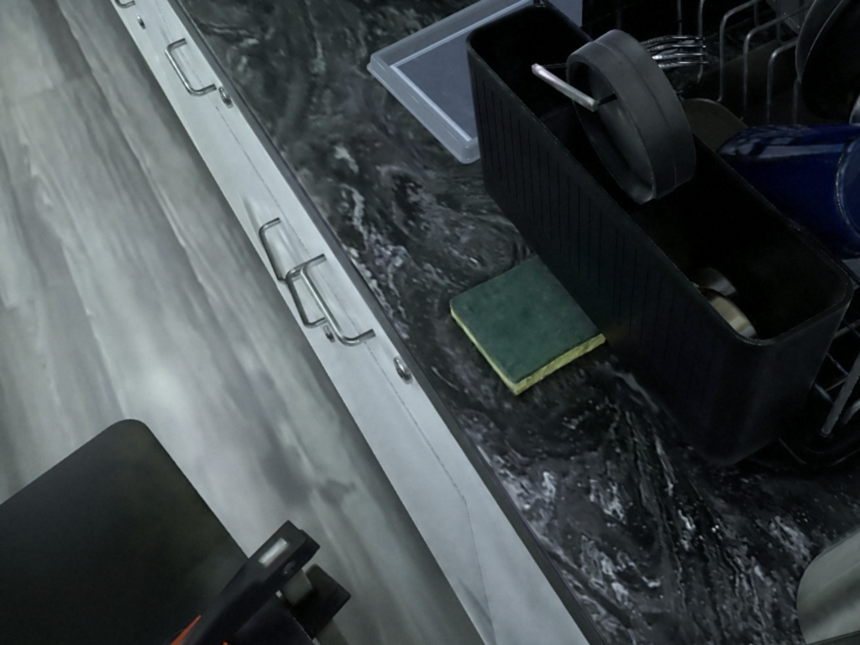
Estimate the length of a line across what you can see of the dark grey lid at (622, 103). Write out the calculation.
Physical size ≈ 8.0 cm
Edge pixels: (580, 48), (683, 182)
Apparent size = sqrt((683 - 580)^2 + (182 - 48)^2) = 169 px
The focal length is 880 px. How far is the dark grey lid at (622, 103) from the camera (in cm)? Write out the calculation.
Depth = focal length * physical size / apparent size = 880 * 8.0 / 169 = 41.7 cm
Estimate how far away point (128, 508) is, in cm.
55.0
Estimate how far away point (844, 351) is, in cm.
52.9
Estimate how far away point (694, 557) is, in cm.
48.2
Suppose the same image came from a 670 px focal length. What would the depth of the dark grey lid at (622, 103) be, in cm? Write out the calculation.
Depth = focal length * physical size / apparent size = 670 * 8.0 / 169 = 31.7 cm
